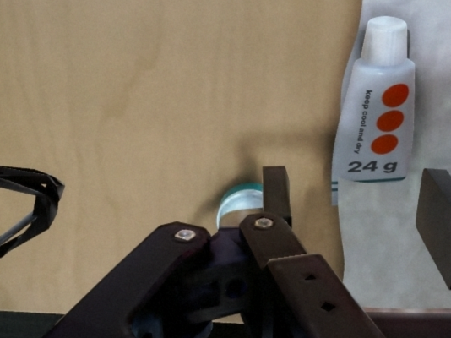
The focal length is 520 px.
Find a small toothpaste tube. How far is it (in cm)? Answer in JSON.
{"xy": [382, 89], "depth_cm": 21.5}
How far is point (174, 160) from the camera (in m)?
0.25
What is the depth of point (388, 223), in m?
0.26
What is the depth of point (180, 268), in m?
0.11
